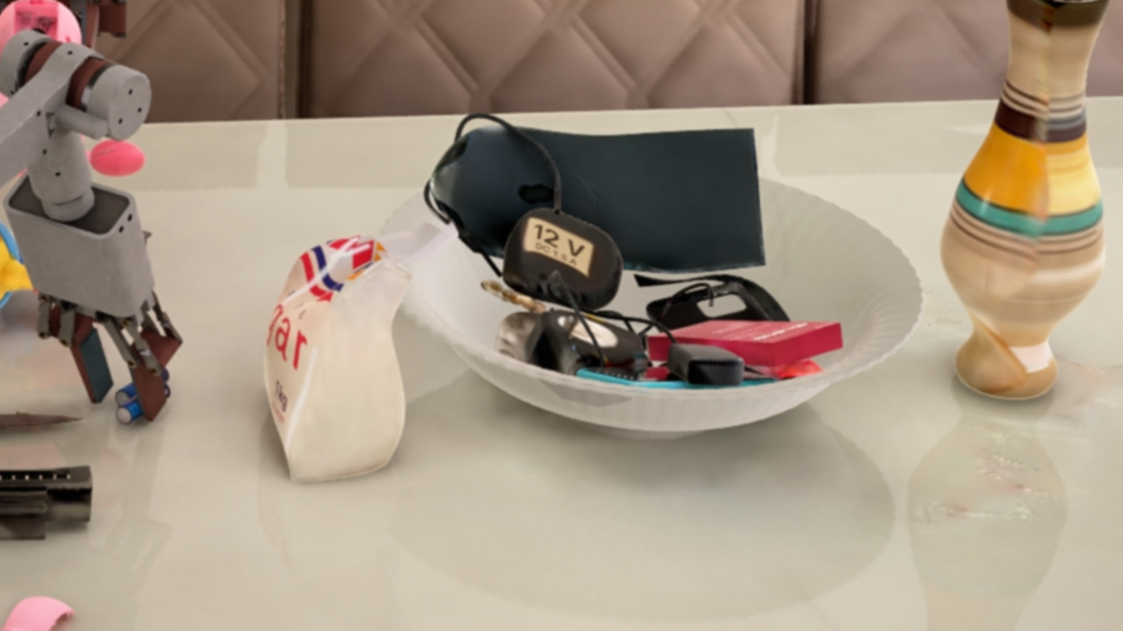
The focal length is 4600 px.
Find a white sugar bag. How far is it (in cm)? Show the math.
Position in the image: (336, 405)
Endpoints: (306, 480), (375, 237)
Size in pixels = sqrt((375 - 306)^2 + (480 - 237)^2) = 253 px
True size: about 17.4 cm
Distance from the camera = focal length * true size / size in pixels = 4600 * 17.4 / 253 = 316.4 cm
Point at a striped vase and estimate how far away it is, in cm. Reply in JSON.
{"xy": [1043, 246], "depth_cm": 322.4}
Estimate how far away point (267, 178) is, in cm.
354.7
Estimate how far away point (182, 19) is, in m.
3.820
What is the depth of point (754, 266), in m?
3.357
